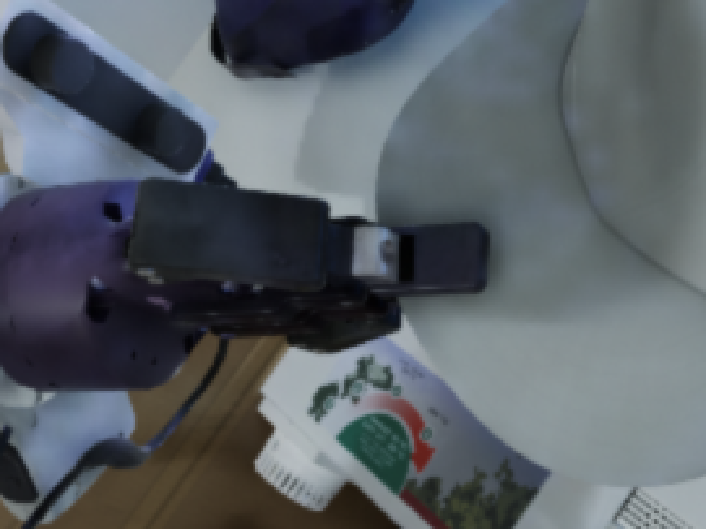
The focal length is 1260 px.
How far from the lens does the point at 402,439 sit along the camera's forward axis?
83.5cm

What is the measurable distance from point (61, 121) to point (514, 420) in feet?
0.680

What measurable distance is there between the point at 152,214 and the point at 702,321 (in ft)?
0.538

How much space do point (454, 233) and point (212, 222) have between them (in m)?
0.074

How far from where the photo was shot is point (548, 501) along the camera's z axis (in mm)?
744

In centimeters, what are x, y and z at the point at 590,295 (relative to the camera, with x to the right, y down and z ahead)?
(7.0, 0.9, 37.4)

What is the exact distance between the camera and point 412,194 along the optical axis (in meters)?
0.411

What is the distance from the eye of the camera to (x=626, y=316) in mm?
372

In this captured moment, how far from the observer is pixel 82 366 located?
430 mm

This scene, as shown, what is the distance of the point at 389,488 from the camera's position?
2.702 feet

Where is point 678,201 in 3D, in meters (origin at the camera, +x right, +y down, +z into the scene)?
(0.090, -0.017, 0.346)

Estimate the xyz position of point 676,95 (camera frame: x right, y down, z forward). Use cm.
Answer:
(8.5, -4.5, 33.1)

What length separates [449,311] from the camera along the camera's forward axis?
1.283ft

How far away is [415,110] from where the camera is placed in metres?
0.422

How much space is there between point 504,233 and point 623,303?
4.3 centimetres

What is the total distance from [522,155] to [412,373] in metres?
0.472

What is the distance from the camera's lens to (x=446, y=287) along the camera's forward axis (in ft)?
1.266
